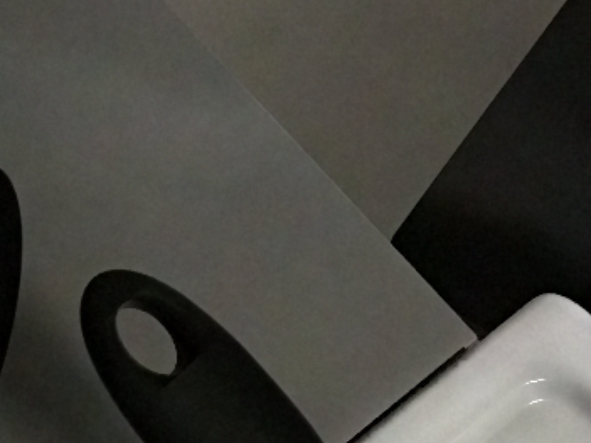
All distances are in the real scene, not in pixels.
How far off is the spot at pixel (218, 34) from the spot at pixel (457, 54)? Tell me briefly.
Roughly 1.7 ft in a straight line.
How far off is the saucepan near (226, 396) from the spot at pixel (160, 369)? Tell me briefly.
Roughly 0.4 ft in a straight line.
How far off is the spot at pixel (211, 34) from the spot at pixel (524, 5)? Tell me briefly.
Roughly 2.3 ft in a straight line.
How far off is the spot at pixel (455, 403) from the spot at pixel (367, 58)? Tell me briefly.
Roughly 4.4 ft in a straight line.
camera to the saucepan near (226, 396) distance pls
Tell me briefly.
Close to 0.6 ft.
How much distance separates the camera from the spot at pixel (211, 34)? Tell me briefly.
Looks like 5.2 ft.
